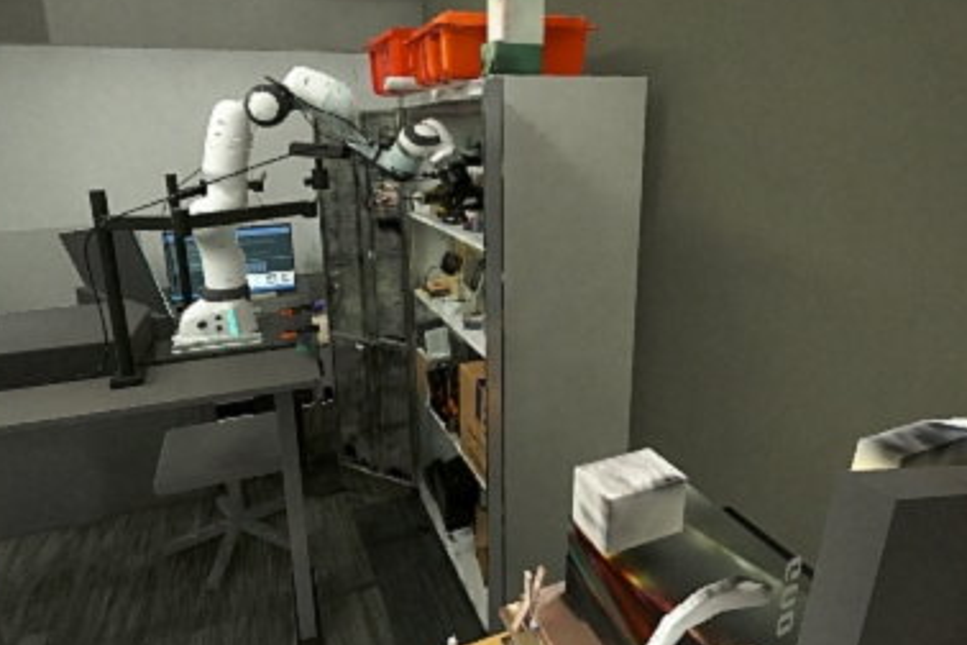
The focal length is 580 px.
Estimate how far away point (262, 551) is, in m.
2.395
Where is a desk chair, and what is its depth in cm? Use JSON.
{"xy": [205, 459], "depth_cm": 216.9}
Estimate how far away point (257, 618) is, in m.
2.066
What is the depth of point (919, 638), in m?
0.344
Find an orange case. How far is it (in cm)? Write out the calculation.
Pixel: (433, 47)
Edge pixels: (445, 12), (445, 87)
Apparent size = 87 - 12 = 75 px
Actual size ≈ 19.0 cm
Distance from the camera = focal length · actual size / apparent size = 580 · 19.0 / 75 = 146.9 cm
